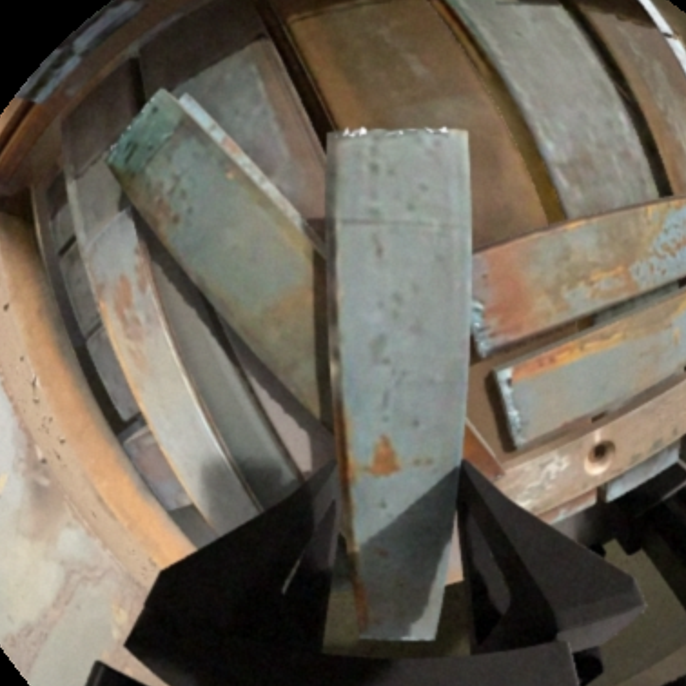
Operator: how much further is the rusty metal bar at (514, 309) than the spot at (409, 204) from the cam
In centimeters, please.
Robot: 2.9 centimetres
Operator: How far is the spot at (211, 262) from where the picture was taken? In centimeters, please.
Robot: 11.4 centimetres
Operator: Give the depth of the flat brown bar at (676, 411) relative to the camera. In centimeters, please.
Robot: 11.0 centimetres
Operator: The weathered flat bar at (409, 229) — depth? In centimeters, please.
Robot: 8.8 centimetres
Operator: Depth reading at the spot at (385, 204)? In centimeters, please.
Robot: 8.8 centimetres
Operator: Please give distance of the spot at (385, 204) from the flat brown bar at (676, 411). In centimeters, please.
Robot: 19.0 centimetres
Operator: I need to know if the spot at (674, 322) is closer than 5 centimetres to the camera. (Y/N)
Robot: N
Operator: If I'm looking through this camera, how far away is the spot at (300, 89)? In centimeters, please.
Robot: 14.7 centimetres
